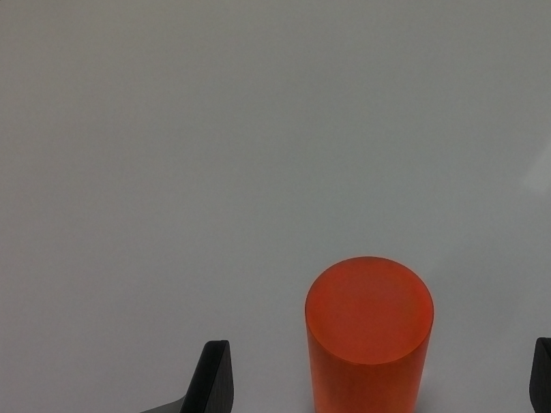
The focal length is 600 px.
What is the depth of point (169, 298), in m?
0.309
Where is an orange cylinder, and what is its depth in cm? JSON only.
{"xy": [374, 371], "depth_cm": 20.1}
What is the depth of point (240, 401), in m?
0.275
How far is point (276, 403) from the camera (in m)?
0.274
